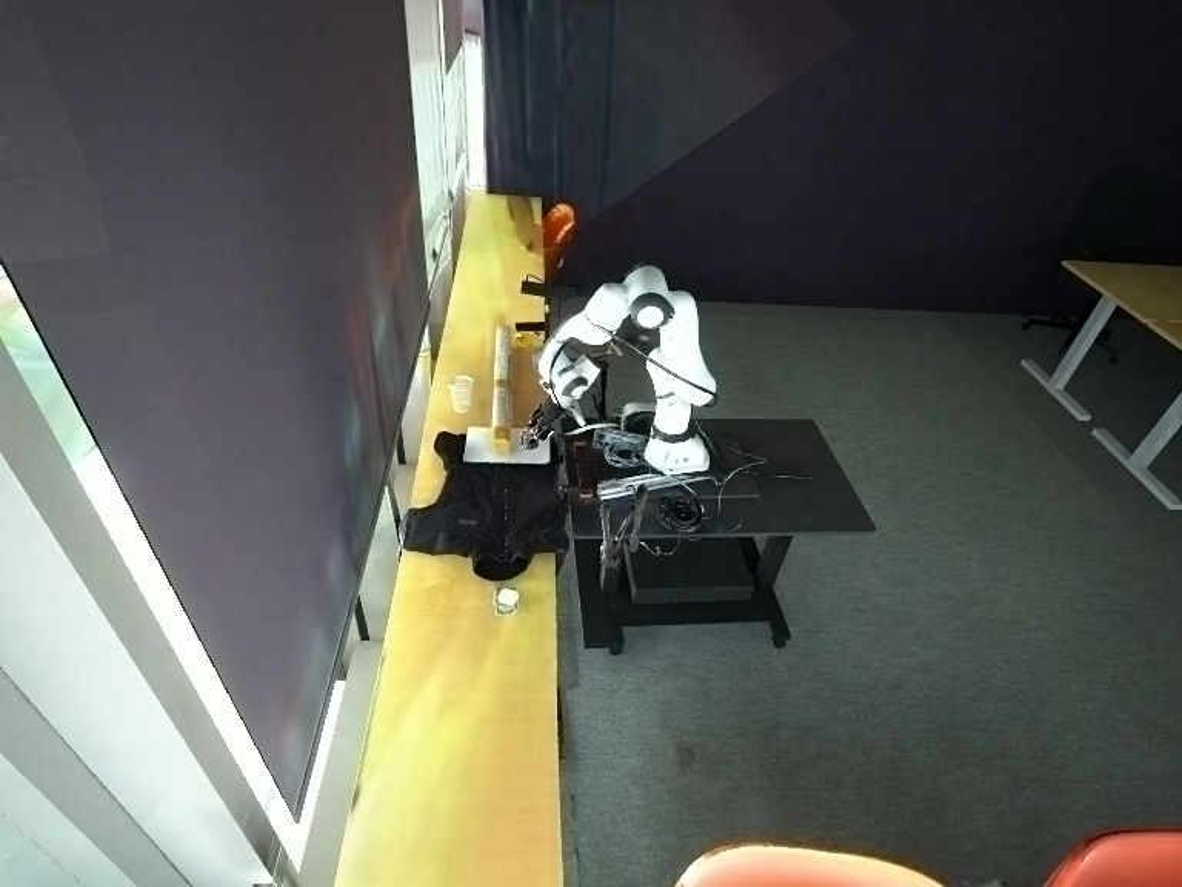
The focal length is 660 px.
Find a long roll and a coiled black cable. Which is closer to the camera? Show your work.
Long roll: pixel (499, 431), depth ≈ 232.8 cm
Coiled black cable: pixel (685, 524), depth ≈ 206.7 cm
Comparison: 206.7 < 232.8
Answer: coiled black cable
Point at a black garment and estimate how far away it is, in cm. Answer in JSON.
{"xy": [497, 528], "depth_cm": 204.8}
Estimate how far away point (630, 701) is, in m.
2.422
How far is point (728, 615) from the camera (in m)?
2.624
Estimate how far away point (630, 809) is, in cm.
213.4
